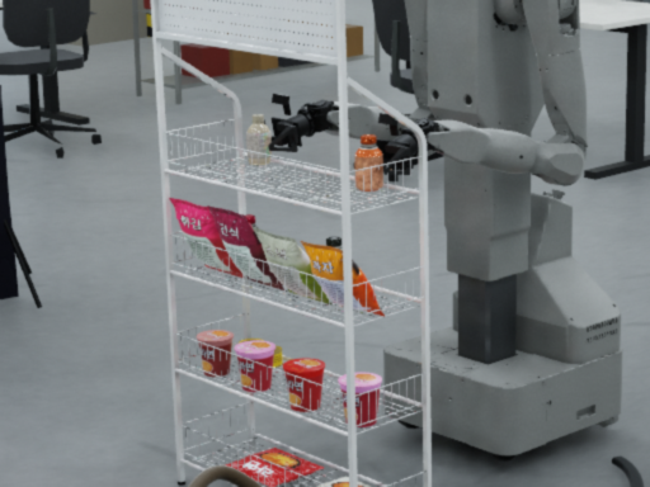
[INFO] the white wire rack @ [287, 48] depth: 4.02 m
[INFO] the surface at [405, 142] depth estimate: 4.22 m
[INFO] closer to viewer the surface at [185, 400] vs the surface at [324, 58]: the surface at [324, 58]
[INFO] the surface at [457, 370] distance to camera: 4.76 m
